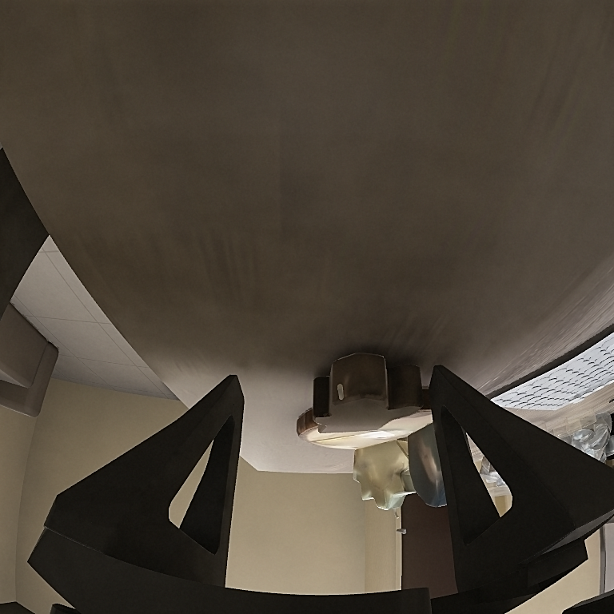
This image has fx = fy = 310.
From the brown candle at pixel (336, 396), how far is the pale green candle at pixel (387, 469)? Use meters. Reply in plain English. -> The brown candle at pixel (336, 396) and the pale green candle at pixel (387, 469) sit about 0.117 m from each other.
distance camera the pale green candle at pixel (387, 469)
Use meters. Reply in plain English. -> Looking through the camera, the pale green candle at pixel (387, 469) is about 0.179 m away.
Is the separation between the brown candle at pixel (336, 396) and the camera under 0.14 m? -> yep
I'd like to know how much farther the surface at (571, 334) is than the surface at (239, 605) from where the camera is. Use meters. Reply in plain English. -> Compared with the surface at (239, 605), the surface at (571, 334) is farther from the lens by 0.068 m.
